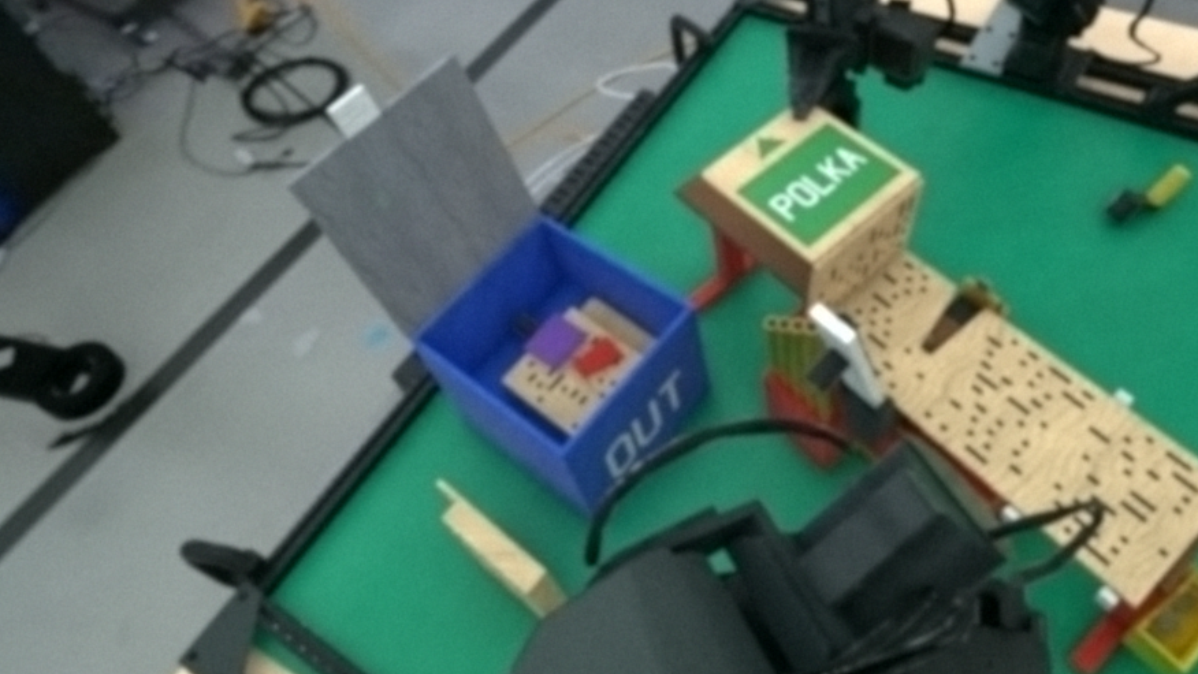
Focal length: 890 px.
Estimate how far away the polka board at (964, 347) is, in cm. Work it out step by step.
Actual size ~ 39.8 cm
Endpoints: (751, 136), (1177, 558)
Size in pixels = sqrt((1177 - 751)**2 + (558 - 136)**2) = 600 px
Distance = focal length * actual size / size in pixels = 890 * 39.8 / 600 = 59.0 cm
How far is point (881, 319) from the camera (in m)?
0.69
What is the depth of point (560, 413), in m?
0.75
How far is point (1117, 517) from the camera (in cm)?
57.3
